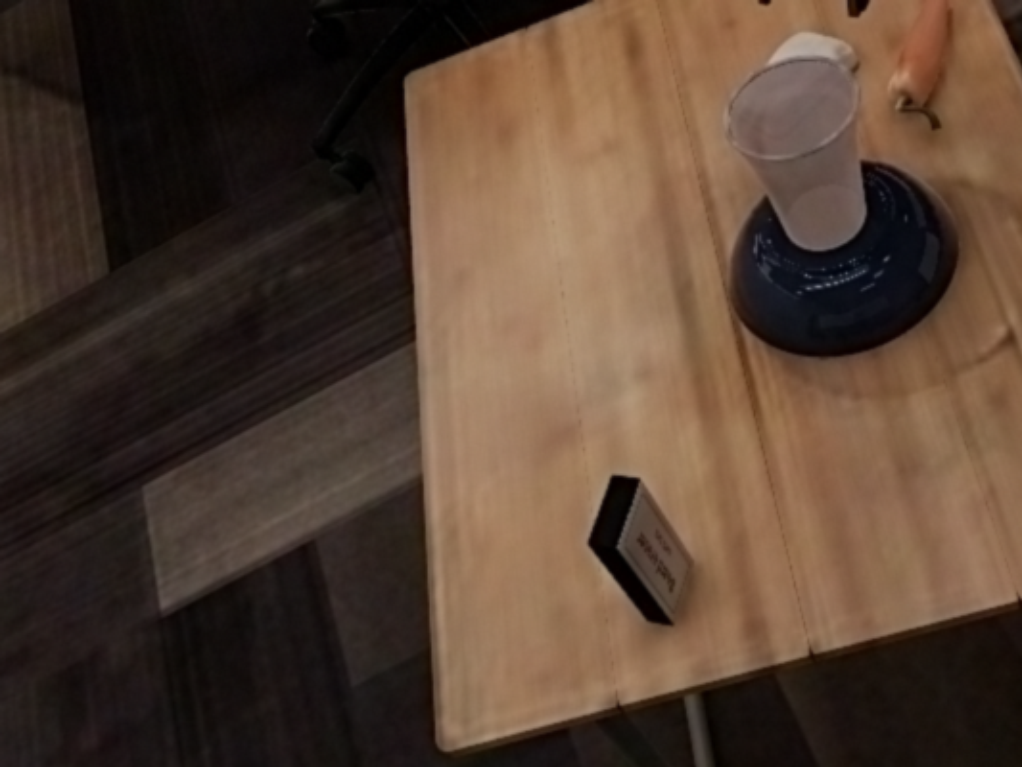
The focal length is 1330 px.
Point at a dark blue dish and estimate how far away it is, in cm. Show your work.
Position in the image: (898, 240)
Edge pixels: (732, 305), (954, 219)
Size in the image = sqrt((954 - 732)^2 + (305 - 219)^2) = 238 px
Real size ≈ 19.6 cm
Distance = focal length * real size / size in the image = 1330 * 19.6 / 238 = 109.5 cm
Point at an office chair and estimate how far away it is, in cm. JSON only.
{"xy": [330, 39], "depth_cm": 239.1}
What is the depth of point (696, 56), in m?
1.334
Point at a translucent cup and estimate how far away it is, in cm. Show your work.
Position in the image: (792, 106)
Edge pixels: (789, 57), (798, 245)
Size in the image = sqrt((798 - 789)^2 + (245 - 57)^2) = 188 px
Real size ≈ 14.7 cm
Distance = focal length * real size / size in the image = 1330 * 14.7 / 188 = 104.0 cm
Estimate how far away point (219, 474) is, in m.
1.988
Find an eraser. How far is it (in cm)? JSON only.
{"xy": [641, 528], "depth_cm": 94.1}
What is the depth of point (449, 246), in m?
1.316
